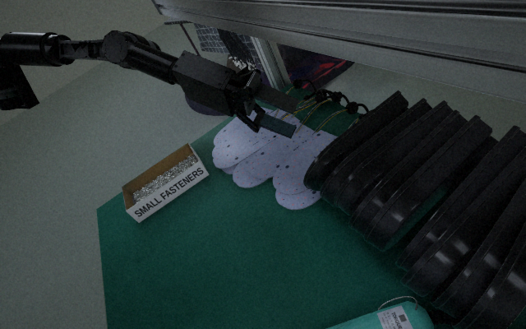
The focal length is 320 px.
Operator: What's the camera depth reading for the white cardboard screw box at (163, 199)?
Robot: 67.2 centimetres
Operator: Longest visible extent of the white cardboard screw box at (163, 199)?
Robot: 19.0 centimetres
